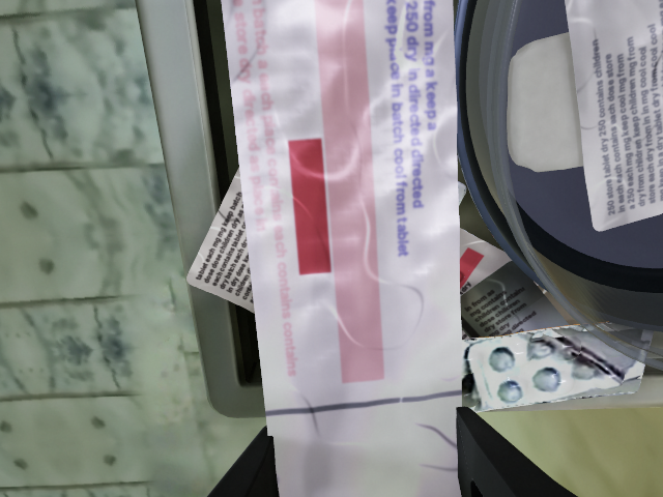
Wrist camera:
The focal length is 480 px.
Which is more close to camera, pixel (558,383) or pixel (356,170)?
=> pixel (356,170)
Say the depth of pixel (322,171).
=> about 9.1 cm
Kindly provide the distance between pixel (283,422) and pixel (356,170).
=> about 5.5 cm
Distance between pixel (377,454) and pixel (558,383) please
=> about 13.4 cm
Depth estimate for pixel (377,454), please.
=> about 10.4 cm
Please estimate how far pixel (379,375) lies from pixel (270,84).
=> about 6.2 cm
